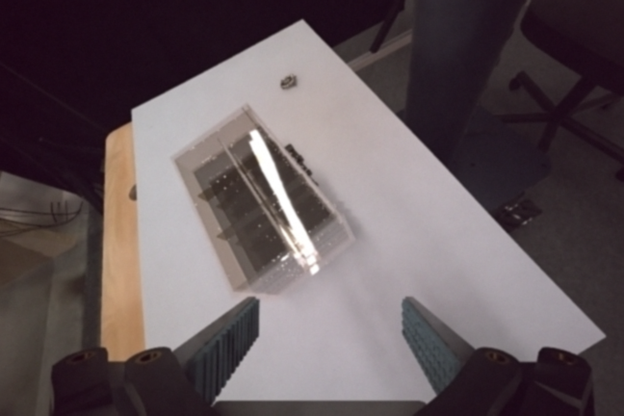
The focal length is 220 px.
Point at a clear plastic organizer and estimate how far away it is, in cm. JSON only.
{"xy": [252, 222], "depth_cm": 23.3}
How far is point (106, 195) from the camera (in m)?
0.48
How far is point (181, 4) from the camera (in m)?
1.03
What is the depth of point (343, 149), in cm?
37.7
